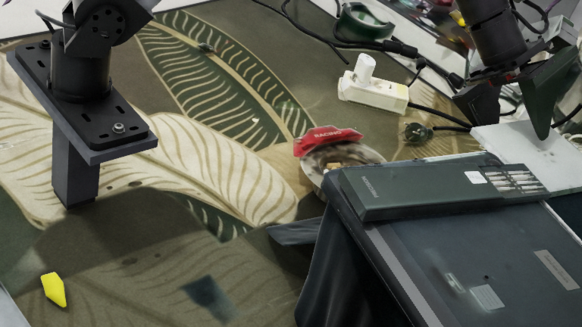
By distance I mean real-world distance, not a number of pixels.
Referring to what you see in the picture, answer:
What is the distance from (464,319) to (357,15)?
0.99 metres

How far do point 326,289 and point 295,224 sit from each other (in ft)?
0.64

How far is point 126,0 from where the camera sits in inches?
26.34

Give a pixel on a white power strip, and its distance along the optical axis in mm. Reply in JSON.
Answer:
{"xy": [384, 100], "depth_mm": 1183}

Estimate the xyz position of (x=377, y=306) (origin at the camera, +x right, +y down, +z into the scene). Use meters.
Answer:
(0.075, 0.124, 0.579)

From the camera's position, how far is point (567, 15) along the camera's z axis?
1414 millimetres

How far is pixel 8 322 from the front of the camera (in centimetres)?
62.4

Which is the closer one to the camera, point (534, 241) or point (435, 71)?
point (534, 241)

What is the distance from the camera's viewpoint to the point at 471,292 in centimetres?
57.7

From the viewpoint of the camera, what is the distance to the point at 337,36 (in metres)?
1.36

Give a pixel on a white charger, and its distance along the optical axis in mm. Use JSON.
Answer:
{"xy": [364, 66], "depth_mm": 1158}

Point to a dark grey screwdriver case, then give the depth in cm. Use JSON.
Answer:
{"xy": [386, 198], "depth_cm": 62.4}

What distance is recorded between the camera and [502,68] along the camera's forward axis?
2.682ft

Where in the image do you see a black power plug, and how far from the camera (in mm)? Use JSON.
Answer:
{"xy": [417, 132], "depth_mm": 1098}

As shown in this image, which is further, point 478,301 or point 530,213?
point 530,213

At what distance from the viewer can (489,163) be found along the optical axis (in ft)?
2.42

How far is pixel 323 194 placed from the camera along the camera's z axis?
0.96 meters

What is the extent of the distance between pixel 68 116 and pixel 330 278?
0.32 metres

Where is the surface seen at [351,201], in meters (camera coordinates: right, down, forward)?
(0.056, 0.036, 0.629)

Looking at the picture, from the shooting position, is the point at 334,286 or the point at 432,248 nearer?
the point at 432,248

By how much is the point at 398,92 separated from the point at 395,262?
650 millimetres

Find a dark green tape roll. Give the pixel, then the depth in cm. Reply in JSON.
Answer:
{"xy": [359, 26], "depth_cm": 135.3}
